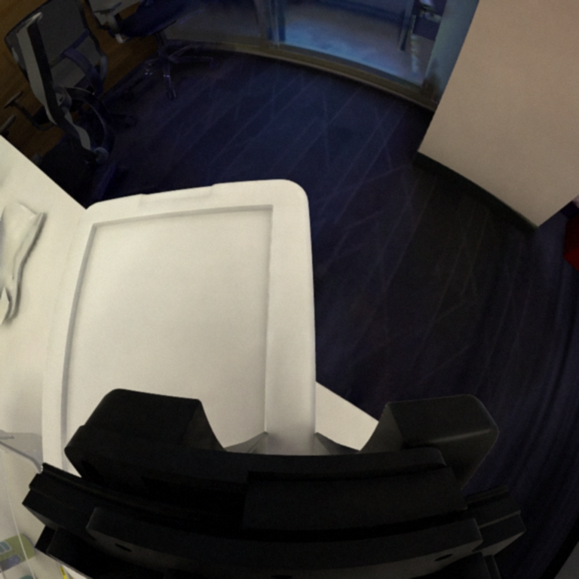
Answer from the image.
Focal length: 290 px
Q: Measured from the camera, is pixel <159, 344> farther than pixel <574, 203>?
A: no
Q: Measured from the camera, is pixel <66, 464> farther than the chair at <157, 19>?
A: no
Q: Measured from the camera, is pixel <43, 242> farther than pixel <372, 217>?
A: no
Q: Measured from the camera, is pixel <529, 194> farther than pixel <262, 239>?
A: yes
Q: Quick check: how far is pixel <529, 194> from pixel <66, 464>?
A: 1545 millimeters
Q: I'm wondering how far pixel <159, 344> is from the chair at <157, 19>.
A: 1852 millimeters
